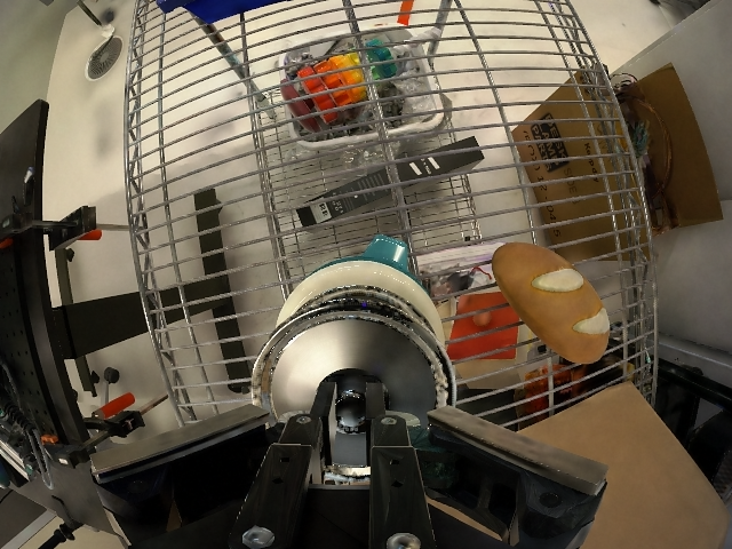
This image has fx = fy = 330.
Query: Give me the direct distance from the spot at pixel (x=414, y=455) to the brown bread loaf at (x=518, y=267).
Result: 192 millimeters
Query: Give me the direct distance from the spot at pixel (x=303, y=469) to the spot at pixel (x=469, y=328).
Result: 439 millimeters
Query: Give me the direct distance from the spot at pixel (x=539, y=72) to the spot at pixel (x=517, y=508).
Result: 1330 millimeters
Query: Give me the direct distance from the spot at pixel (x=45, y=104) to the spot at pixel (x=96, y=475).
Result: 477 millimeters
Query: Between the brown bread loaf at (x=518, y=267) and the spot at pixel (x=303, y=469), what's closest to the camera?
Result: the spot at pixel (x=303, y=469)
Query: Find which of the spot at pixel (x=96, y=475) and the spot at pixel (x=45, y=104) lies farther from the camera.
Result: the spot at pixel (x=45, y=104)
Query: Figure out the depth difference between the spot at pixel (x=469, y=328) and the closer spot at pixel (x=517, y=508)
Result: 411 millimeters
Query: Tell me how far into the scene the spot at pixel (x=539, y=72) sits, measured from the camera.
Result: 940 millimeters
